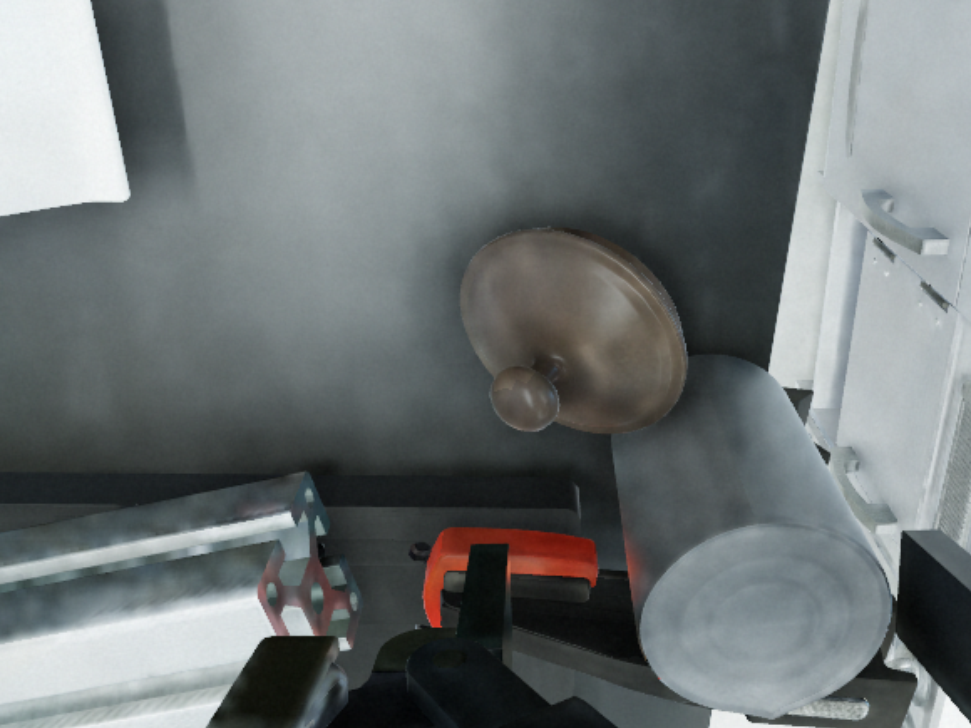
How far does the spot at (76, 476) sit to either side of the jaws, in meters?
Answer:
Roughly 0.141 m to the left.
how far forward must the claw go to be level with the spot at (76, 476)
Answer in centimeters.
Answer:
About 4.0 cm along the axis.
